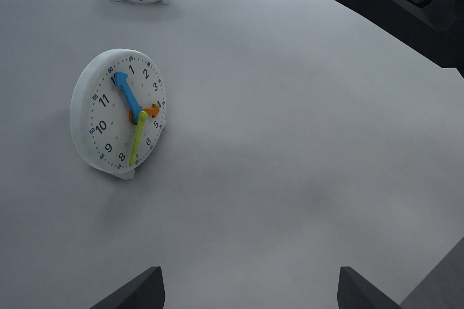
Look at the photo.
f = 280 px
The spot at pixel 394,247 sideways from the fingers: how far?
Approximately 13.6 cm right.
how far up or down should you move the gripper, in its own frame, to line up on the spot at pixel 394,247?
It's 11.2 cm down.
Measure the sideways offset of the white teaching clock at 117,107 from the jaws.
I'd say 9.7 cm left.
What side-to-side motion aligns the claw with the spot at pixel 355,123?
Maybe 12.3 cm right.
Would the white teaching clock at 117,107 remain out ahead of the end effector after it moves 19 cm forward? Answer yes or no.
No
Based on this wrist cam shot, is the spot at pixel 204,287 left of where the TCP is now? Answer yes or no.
Yes
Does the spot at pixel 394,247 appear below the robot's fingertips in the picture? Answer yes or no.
No.
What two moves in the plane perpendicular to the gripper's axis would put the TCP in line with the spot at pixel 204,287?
Move the gripper 4.0 cm left and 9.4 cm down.
